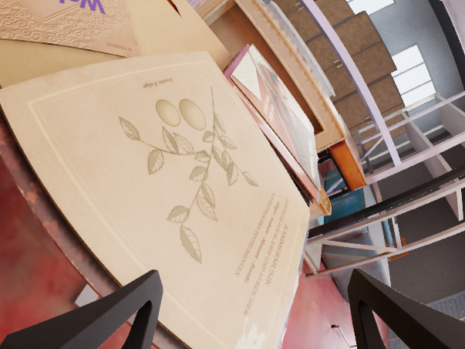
<question>Determine whether the gripper is lined up with the red album @ 267,133 to a tolerance of 40 millimeters.
(a) No (b) Yes</question>
<answer>b</answer>
<question>Compute the lateral displacement of the walzer polka album @ 42,10 from the center of the fingertips.
(a) left by 269 millimeters (b) right by 269 millimeters</question>
<answer>a</answer>
<question>How far must the jaws travel forward to reach the level of the red album @ 267,133?
(a) 549 millimeters (b) 357 millimeters</question>
<answer>b</answer>
<question>The walzer polka album @ 42,10 - up or down from the tool axis in the wrist image?
(a) up (b) down</question>
<answer>a</answer>
<question>My fingers vs the spot at 217,211: how far apart, left to right?
(a) left by 35 millimeters (b) right by 35 millimeters</question>
<answer>a</answer>
